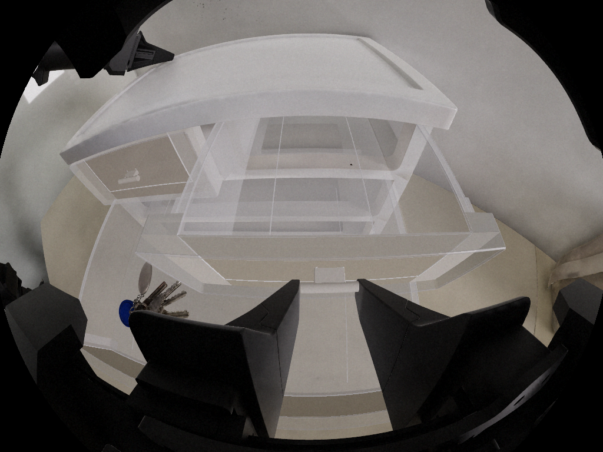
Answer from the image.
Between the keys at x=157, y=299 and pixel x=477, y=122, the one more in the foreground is the keys at x=157, y=299.
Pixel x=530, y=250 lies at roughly 27.9 centimeters from the camera.
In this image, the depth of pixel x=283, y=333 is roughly 6.1 centimeters.
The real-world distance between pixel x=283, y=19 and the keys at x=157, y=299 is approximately 45.9 centimeters.
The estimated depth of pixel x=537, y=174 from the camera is 20.2 centimeters.
